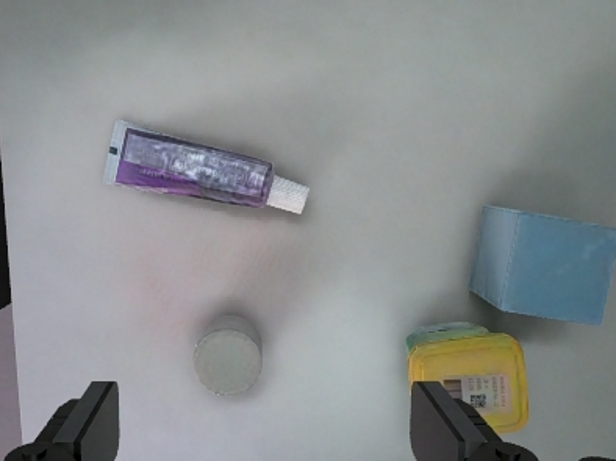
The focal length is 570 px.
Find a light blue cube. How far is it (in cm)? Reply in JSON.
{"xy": [538, 266], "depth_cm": 39.5}
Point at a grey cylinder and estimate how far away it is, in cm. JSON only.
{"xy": [236, 364], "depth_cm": 44.1}
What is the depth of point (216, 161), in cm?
43.6
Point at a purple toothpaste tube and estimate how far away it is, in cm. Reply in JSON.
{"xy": [135, 147], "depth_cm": 46.0}
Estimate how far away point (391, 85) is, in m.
0.453
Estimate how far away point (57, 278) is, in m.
0.477
